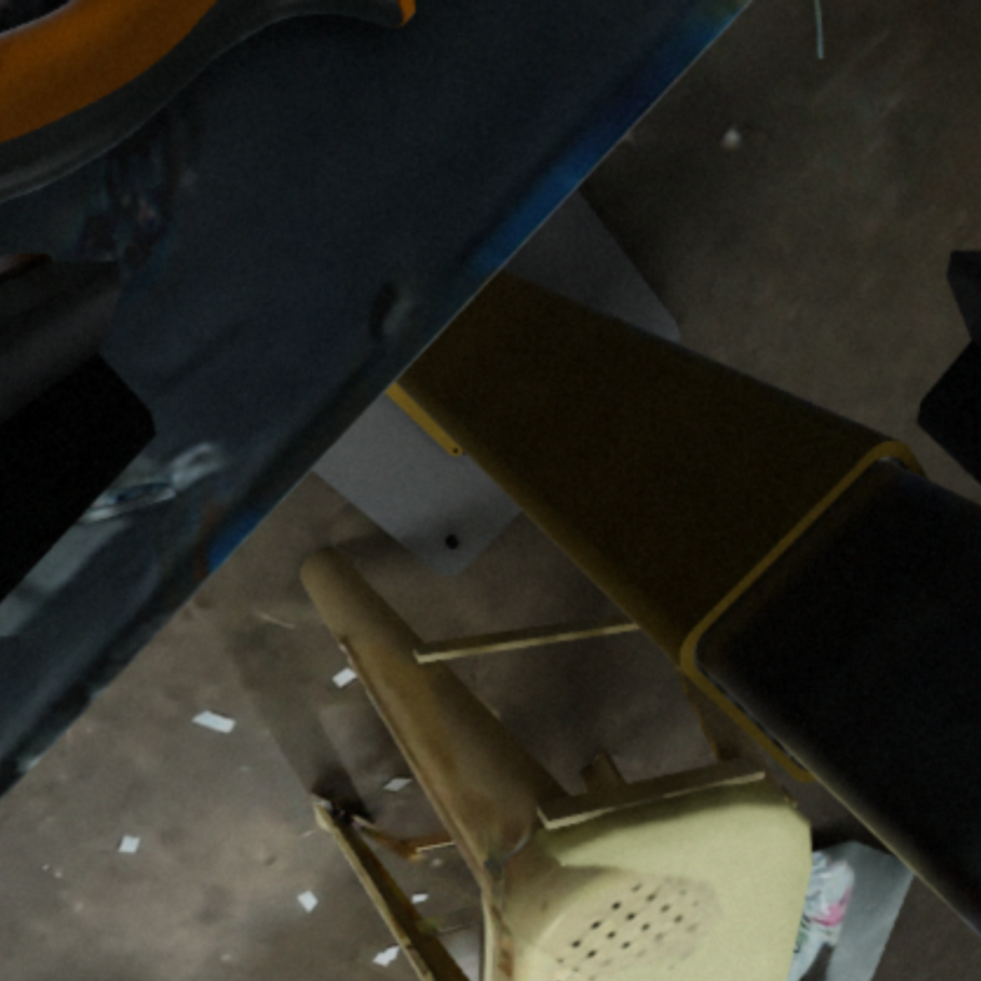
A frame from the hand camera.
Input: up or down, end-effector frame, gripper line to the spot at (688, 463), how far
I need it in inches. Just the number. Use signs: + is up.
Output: -7.2
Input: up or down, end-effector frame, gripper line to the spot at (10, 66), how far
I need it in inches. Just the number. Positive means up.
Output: 1.1
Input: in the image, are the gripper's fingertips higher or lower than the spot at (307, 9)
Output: lower
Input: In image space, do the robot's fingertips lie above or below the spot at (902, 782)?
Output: above
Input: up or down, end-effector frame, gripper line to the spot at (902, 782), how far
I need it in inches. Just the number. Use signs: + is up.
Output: -8.6
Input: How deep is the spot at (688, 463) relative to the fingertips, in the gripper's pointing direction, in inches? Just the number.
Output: 15.3
